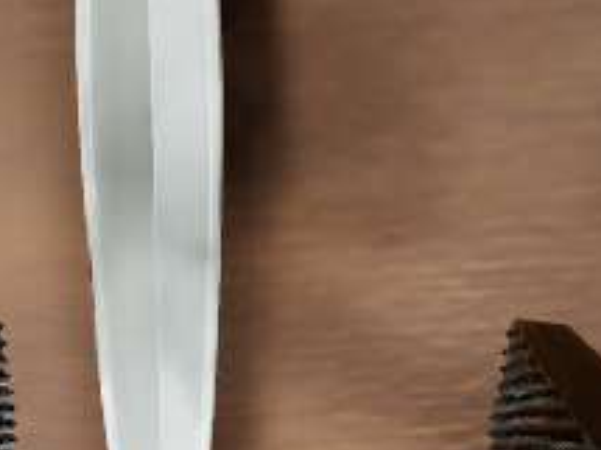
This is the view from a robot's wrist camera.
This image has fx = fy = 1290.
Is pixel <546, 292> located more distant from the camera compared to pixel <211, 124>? yep
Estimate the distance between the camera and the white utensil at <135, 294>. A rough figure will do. 11 cm
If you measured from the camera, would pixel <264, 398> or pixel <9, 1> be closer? pixel <9, 1>
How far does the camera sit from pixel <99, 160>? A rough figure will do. 10 cm
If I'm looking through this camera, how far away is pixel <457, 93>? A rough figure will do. 11 cm
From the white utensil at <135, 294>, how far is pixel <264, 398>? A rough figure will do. 2 cm
